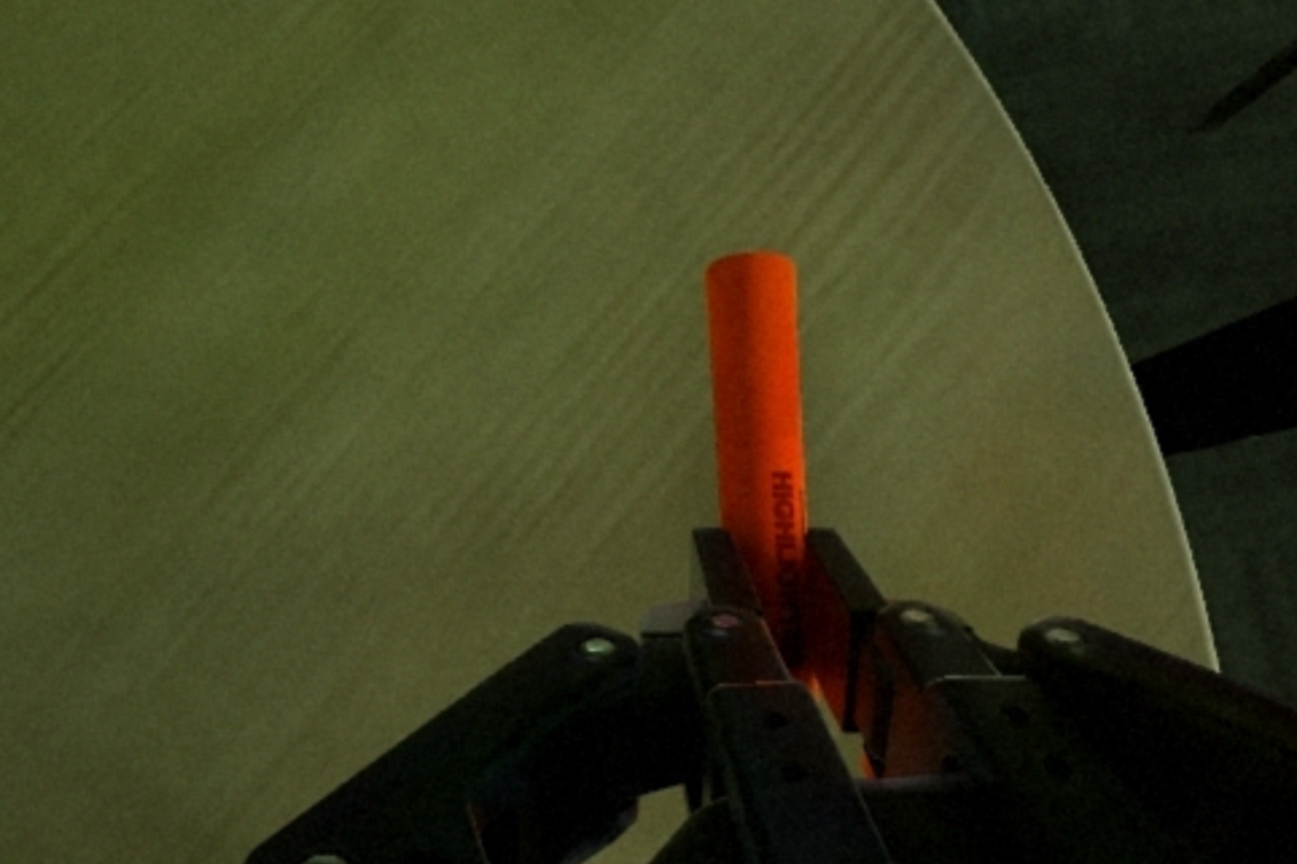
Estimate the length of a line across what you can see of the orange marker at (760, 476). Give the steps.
True size ≈ 1.6 cm
Edge pixels: (719, 479), (804, 474)
Size in the image = √((804 - 719)² + (479 - 474)²) = 85 px
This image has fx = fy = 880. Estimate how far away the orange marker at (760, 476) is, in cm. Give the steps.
Depth = focal length × true size / size in the image = 880 × 1.6 / 85 = 16.6 cm
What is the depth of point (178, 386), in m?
0.224
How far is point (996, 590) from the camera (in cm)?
21.9
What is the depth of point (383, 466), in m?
0.222
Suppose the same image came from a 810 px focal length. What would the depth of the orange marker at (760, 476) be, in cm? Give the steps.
Depth = focal length × true size / size in the image = 810 × 1.6 / 85 = 15.2 cm
